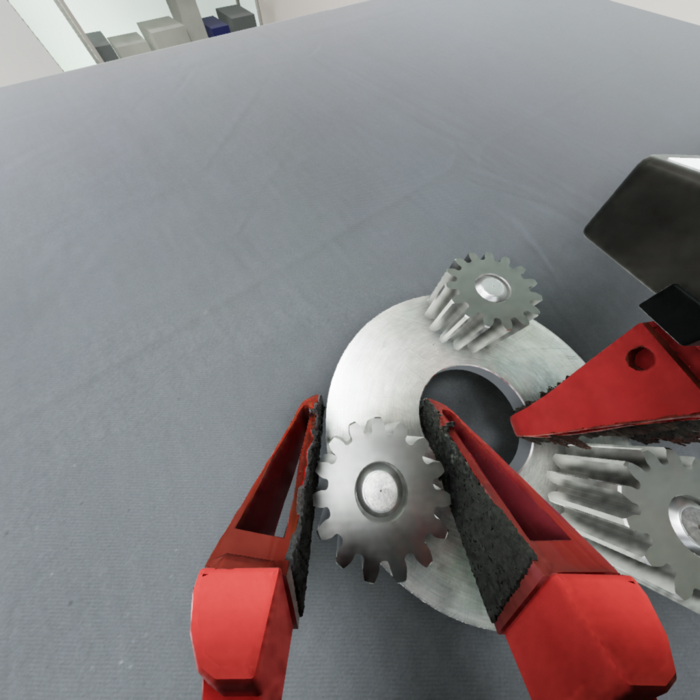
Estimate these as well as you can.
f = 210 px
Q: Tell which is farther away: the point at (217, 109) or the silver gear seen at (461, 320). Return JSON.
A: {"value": "point at (217, 109)"}
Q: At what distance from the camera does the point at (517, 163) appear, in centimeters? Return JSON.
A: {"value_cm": 21.7}
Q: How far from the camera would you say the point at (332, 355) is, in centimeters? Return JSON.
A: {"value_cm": 13.5}
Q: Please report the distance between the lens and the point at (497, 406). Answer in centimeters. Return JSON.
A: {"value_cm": 12.6}
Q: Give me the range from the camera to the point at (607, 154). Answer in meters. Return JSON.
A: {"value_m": 0.227}
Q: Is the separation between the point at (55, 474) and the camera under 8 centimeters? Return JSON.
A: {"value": false}
